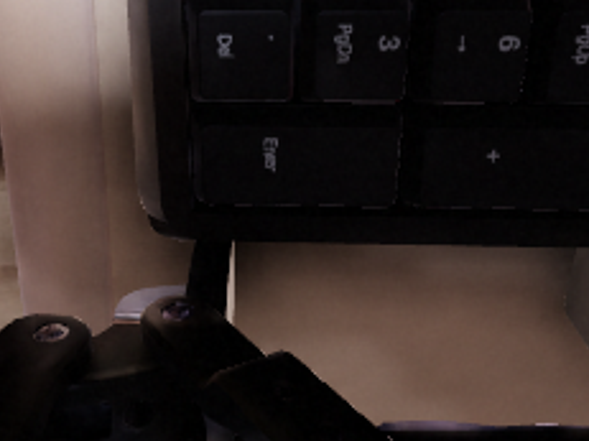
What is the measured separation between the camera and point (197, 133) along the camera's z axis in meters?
0.13

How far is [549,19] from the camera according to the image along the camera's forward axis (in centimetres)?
12.4

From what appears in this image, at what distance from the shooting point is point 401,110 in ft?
0.45

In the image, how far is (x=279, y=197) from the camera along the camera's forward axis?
13.4cm

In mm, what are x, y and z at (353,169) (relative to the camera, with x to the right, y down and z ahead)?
(10, -9, 133)

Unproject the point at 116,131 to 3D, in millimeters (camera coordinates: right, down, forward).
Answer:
(-36, -18, 152)

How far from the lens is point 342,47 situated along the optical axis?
0.407 feet

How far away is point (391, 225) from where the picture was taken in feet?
0.46

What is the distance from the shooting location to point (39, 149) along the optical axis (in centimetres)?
15.5

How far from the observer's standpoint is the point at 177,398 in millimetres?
115

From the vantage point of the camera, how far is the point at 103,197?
0.519 feet
